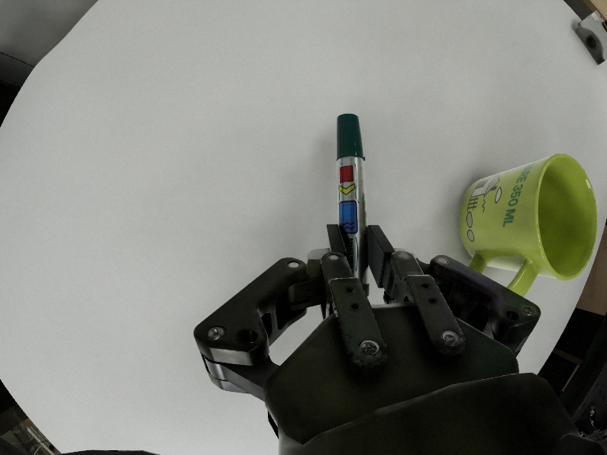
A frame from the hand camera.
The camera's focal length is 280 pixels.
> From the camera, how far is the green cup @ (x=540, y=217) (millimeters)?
188 millimeters.
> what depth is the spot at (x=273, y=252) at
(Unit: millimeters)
216 millimeters.
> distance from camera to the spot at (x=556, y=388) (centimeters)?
52.9 centimeters.
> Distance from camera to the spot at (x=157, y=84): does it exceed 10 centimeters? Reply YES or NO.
YES.
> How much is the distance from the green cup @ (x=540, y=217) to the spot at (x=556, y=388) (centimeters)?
90.4 centimeters.
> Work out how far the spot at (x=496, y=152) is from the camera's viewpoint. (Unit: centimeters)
21.8 centimeters.
